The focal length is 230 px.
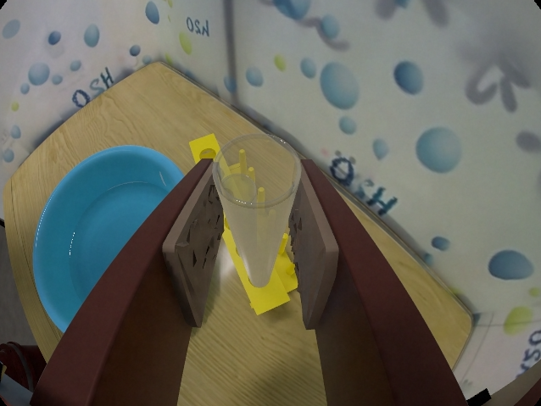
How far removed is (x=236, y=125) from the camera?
406 mm

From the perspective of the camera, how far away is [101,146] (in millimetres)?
378

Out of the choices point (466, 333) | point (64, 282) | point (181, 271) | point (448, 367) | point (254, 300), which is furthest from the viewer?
point (466, 333)

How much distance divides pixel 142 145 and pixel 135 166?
11.5 cm

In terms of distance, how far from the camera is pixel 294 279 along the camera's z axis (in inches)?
11.34

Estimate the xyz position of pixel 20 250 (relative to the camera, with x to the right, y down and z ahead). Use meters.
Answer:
(-0.520, 0.099, 0.264)

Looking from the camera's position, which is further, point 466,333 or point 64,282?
point 466,333

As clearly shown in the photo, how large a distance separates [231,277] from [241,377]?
0.138 meters

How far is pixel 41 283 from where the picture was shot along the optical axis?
182 mm

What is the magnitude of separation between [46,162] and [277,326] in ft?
2.012

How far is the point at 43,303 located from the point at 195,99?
45.9 centimetres

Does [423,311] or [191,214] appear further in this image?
[423,311]

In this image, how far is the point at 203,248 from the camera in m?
0.046

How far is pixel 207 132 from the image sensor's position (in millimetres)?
397

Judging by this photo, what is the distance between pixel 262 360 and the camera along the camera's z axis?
0.245m

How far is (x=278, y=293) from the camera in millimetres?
208

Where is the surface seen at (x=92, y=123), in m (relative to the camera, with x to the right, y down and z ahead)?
(-0.422, -0.190, 0.408)

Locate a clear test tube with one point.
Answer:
[247, 200]
